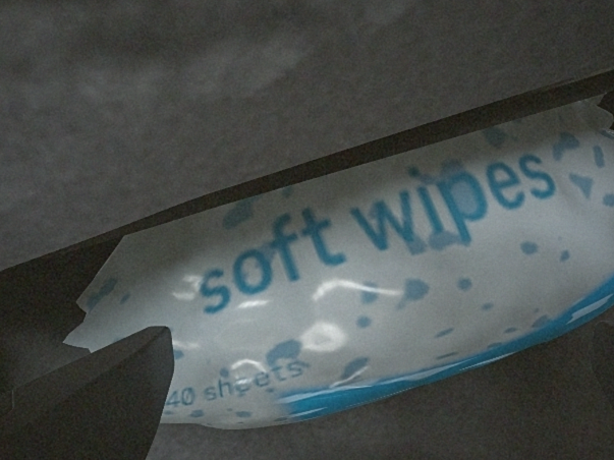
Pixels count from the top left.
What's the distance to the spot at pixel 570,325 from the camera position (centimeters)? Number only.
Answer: 17.6
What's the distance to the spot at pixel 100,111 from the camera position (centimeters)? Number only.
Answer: 8.6
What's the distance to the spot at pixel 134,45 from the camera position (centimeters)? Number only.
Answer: 7.9
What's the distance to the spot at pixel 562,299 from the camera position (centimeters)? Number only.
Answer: 16.7
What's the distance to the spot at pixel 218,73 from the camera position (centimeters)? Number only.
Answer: 8.7
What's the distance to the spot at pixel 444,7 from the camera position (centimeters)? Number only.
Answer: 9.0
